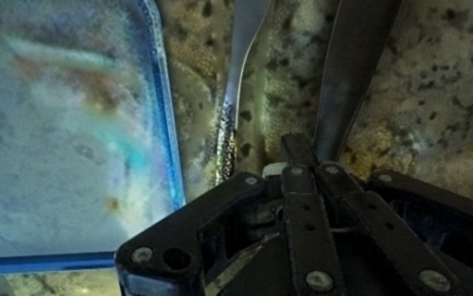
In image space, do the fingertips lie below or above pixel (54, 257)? Above
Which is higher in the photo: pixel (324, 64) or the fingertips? Pixel (324, 64)
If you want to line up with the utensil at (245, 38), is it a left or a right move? Left
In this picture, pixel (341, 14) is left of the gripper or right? Right
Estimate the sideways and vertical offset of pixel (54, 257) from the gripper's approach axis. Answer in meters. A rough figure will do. 0.15 meters to the left, 0.08 meters down
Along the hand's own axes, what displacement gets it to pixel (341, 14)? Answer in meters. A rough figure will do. 0.02 meters to the right, 0.06 meters up, 0.01 meters forward
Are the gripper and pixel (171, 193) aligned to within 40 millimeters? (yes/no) No
